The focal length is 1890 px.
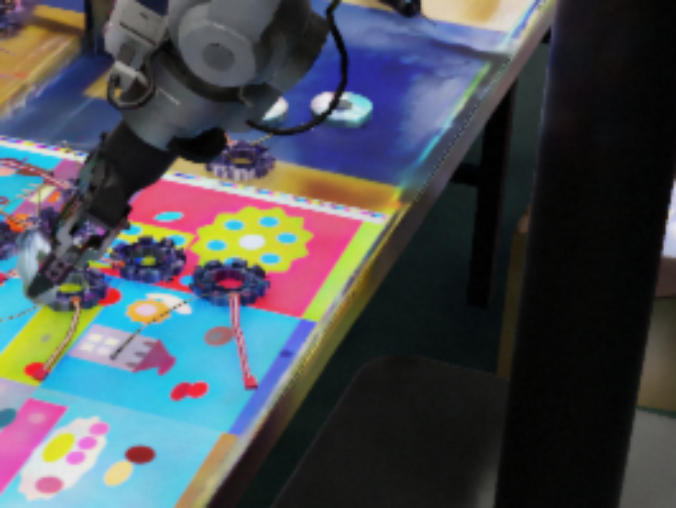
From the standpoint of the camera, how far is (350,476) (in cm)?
208.7

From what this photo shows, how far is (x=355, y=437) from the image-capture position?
2149mm

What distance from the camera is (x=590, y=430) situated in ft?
6.10

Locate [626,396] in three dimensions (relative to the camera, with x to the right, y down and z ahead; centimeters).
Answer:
(28.3, 14.0, 186.0)

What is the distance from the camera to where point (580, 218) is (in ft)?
5.72

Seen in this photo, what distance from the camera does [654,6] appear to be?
1.63m

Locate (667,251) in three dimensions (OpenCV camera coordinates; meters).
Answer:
(0.477, -0.003, 2.760)

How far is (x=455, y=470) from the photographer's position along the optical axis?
2.10 metres

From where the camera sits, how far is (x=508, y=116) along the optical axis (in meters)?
2.70

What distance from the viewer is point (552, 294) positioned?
179.6 cm

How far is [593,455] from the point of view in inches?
73.95

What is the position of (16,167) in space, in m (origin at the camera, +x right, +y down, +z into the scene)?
(-0.292, -0.079, 1.712)
